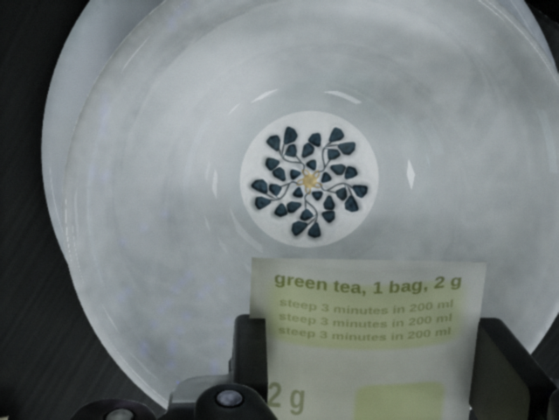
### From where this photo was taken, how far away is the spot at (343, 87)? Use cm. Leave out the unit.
23.3

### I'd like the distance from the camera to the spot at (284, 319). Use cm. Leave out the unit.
15.7

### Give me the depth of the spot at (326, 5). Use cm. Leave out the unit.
19.0

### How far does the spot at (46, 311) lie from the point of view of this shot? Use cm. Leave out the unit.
26.0

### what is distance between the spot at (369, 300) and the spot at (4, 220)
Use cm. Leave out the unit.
15.6

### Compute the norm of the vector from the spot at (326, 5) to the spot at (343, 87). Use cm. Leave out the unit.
4.7

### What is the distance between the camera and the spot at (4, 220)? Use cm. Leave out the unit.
25.1

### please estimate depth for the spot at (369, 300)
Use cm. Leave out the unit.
15.6

